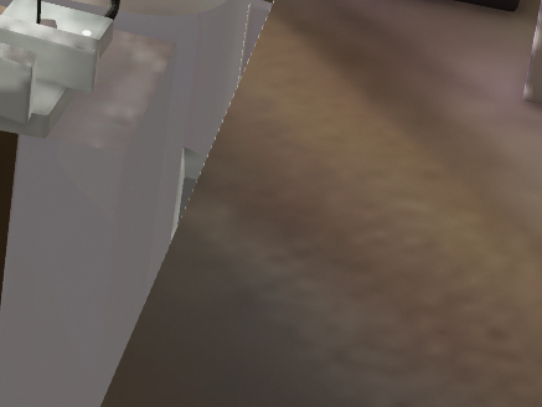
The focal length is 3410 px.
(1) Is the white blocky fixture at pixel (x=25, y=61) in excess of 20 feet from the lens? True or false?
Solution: false
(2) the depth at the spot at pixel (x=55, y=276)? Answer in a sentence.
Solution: The spot at pixel (x=55, y=276) lies at roughly 9.7 feet from the camera.
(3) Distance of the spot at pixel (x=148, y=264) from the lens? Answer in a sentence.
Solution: From where the picture was taken, the spot at pixel (x=148, y=264) is about 10.4 feet away.
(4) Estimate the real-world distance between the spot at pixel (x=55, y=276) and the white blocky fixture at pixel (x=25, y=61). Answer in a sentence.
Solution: The spot at pixel (x=55, y=276) and the white blocky fixture at pixel (x=25, y=61) sit about 0.7 feet from each other.
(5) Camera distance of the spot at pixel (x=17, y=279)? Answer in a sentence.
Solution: From the viewpoint of this photo, the spot at pixel (x=17, y=279) is 9.7 feet away.
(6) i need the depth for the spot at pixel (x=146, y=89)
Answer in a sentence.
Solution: The estimated depth of the spot at pixel (x=146, y=89) from the camera is 9.8 feet.
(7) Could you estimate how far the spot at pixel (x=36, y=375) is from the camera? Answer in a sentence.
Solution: From the lens, the spot at pixel (x=36, y=375) is about 9.9 feet away.
